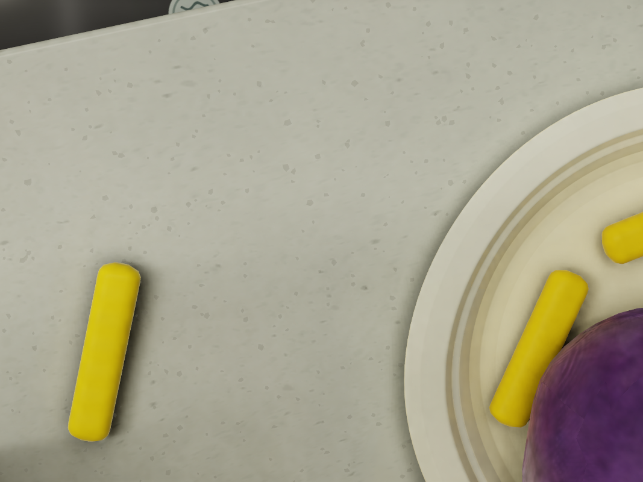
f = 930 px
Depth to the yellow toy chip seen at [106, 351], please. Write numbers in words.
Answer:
eleven inches
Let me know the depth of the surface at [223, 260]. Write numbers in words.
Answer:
eleven inches
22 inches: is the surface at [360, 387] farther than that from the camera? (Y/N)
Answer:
N
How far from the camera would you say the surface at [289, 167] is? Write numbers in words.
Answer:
eleven inches
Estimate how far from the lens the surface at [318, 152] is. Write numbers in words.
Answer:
eleven inches
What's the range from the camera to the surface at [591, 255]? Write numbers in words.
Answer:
twelve inches
